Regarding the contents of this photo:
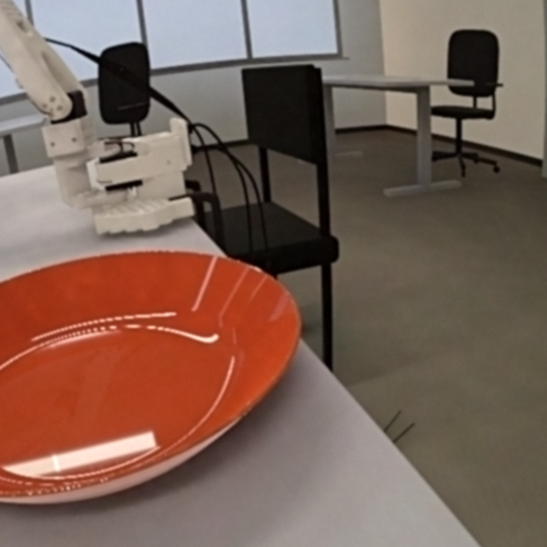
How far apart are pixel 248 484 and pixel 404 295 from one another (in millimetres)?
1849

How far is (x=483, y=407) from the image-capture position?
4.297ft

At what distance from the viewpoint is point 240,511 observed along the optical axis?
0.164 meters

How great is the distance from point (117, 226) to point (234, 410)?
0.289 m

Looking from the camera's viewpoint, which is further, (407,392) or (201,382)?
(407,392)

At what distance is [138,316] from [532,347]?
62.03 inches

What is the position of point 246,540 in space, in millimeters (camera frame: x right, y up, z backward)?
(-7, -84, -152)

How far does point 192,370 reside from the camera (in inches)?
9.53

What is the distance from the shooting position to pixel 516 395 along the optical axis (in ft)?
4.397

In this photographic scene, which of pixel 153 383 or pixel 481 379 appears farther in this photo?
pixel 481 379

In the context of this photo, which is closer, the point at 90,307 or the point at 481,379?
the point at 90,307

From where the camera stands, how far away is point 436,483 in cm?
107.4

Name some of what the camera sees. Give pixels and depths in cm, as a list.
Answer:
- black chair [280, 117]: 128.5 cm
- orange plate [130, 333]: 28.0 cm

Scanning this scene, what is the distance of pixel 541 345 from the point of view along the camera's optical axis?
1.567 meters

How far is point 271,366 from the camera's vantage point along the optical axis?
0.669 ft

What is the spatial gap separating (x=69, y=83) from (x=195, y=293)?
28.9 cm

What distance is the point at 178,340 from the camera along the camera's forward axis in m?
0.269

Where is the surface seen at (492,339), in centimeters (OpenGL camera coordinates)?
(71.7, -20.2, -162.2)
